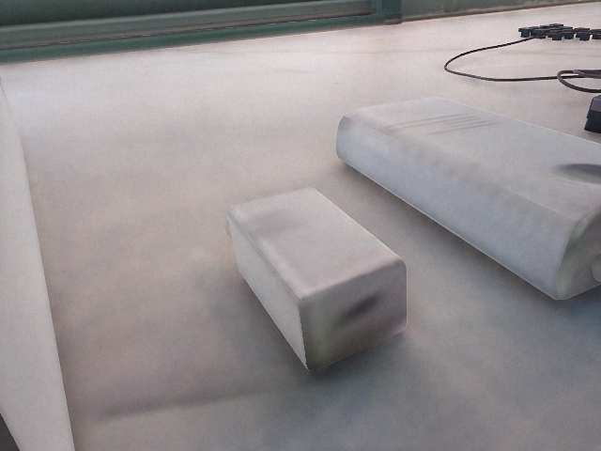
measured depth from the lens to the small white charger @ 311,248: 13 centimetres.
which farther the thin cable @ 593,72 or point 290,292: The thin cable @ 593,72.
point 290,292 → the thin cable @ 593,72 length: 36 centimetres.
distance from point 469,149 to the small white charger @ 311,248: 9 centimetres.
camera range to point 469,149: 19 centimetres.
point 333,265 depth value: 13 centimetres.
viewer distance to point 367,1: 86 centimetres.
